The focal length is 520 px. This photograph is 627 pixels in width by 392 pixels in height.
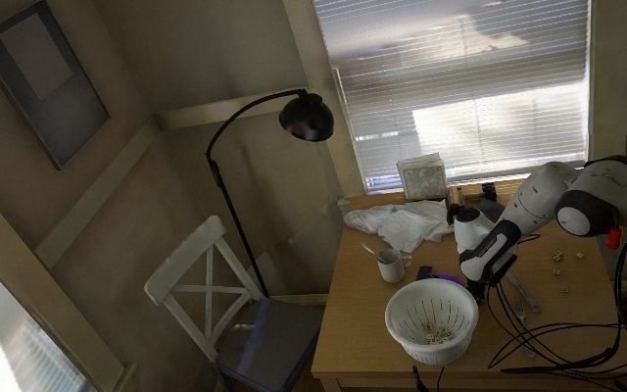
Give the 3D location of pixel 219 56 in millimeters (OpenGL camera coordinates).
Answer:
(-373, 557, -2080)

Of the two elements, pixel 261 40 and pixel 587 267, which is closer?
pixel 587 267

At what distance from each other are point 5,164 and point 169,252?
88.0cm

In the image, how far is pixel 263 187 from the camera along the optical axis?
2464 mm

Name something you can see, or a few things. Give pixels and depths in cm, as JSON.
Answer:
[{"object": "pale square block", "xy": [427, 188], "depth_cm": 213.1}, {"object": "paper towel", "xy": [400, 222], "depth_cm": 202.7}, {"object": "white colander", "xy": [420, 354], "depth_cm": 145.2}, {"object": "white mug", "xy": [387, 272], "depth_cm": 180.0}, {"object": "floor lamp", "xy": [303, 113], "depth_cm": 180.7}, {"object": "chair", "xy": [252, 355], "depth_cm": 214.0}]

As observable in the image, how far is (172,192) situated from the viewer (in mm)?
2409

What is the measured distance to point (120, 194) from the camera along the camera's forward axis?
207.0 cm

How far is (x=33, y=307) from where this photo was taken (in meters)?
1.608

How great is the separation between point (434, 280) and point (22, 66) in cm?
146.3

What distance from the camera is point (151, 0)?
1.984 m

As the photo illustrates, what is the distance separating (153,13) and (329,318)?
4.364 ft

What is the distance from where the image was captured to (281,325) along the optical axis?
2.223 m

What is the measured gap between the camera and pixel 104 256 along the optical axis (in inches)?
76.70

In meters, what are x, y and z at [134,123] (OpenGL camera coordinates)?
(-0.753, 0.303, -2.197)

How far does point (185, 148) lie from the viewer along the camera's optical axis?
2397 millimetres

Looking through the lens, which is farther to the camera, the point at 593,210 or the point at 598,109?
the point at 598,109

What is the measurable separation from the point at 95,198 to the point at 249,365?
0.885 meters

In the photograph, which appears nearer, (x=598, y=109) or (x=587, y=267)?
(x=587, y=267)
